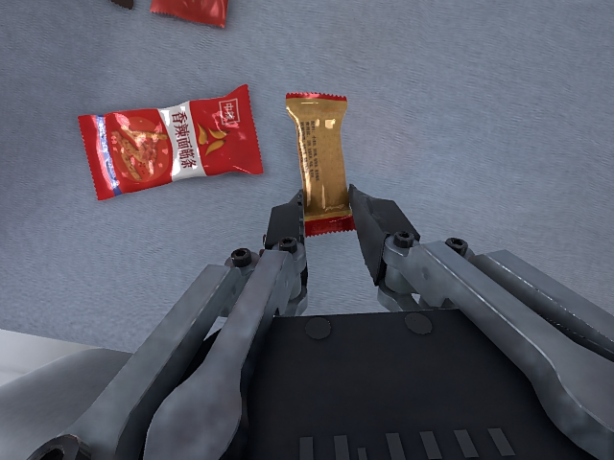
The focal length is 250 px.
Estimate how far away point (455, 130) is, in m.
0.184
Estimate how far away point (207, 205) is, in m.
0.186
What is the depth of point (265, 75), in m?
0.184
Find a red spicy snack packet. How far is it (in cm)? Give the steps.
Position in the image: (171, 143)
Edges: (88, 160), (256, 128)
Apparent size = sqrt((256 - 88)^2 + (160 - 128)^2) = 171 px
True size ≈ 12.7 cm
Distance = focal length * true size / apparent size = 250 * 12.7 / 171 = 18.6 cm
